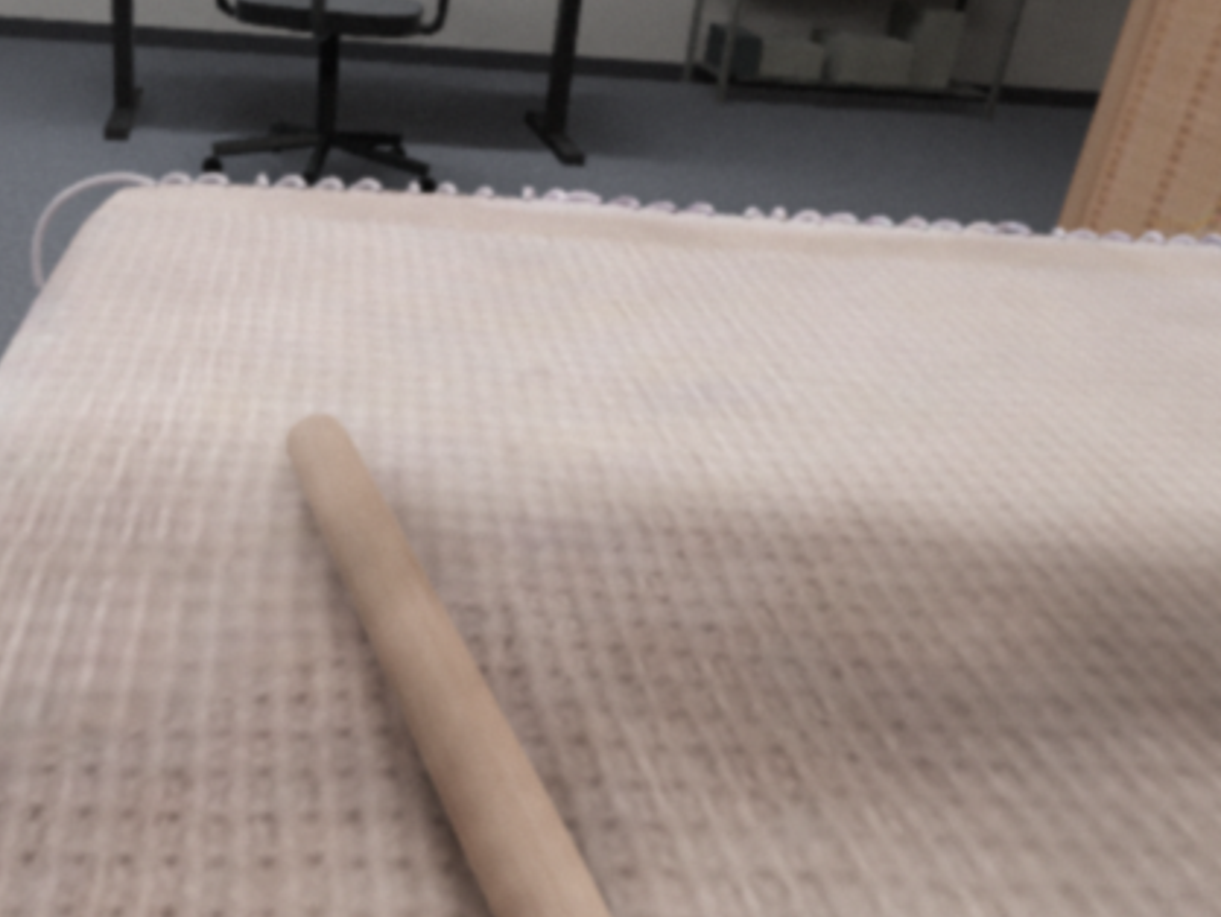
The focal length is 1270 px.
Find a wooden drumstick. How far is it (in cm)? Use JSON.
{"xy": [433, 690], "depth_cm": 23.6}
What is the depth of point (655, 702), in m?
0.26
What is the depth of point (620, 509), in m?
0.34
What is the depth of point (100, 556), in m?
0.30
